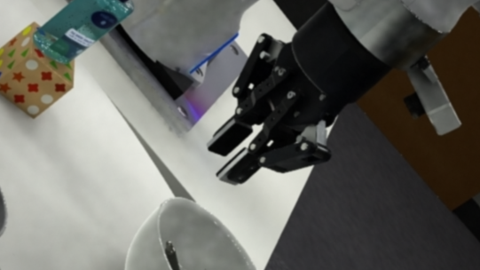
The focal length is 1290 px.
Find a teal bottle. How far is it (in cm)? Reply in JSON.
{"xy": [104, 15], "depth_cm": 115.8}
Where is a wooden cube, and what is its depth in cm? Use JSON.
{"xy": [16, 64], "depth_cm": 117.1}
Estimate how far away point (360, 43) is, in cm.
99.2
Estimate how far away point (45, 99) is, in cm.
119.6
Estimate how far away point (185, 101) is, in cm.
149.8
